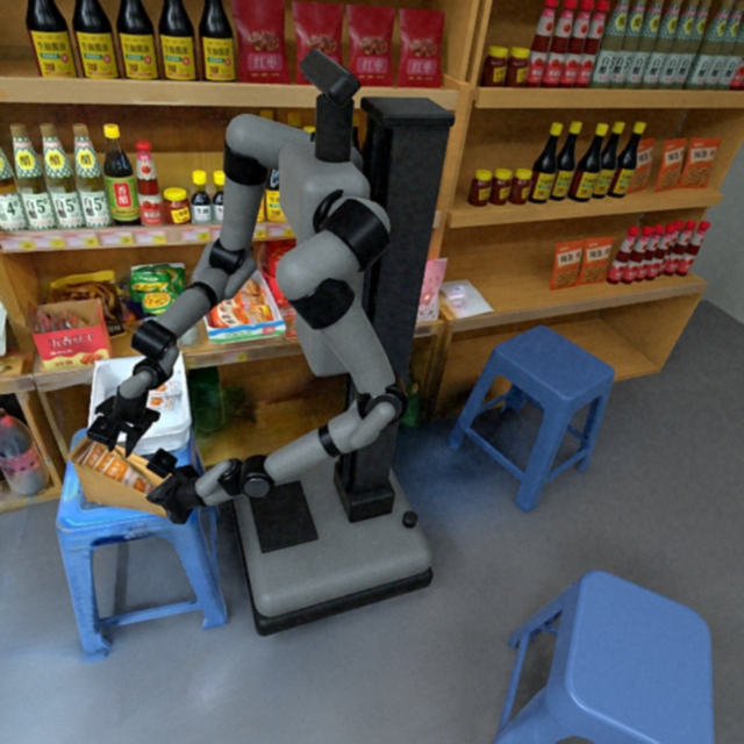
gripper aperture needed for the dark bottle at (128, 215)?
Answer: 0.07m
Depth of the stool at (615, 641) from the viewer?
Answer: 1.05m
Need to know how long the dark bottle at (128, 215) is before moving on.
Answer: 0.20m
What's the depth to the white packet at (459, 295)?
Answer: 1.89m
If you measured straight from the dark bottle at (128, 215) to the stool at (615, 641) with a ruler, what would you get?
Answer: 1.43m
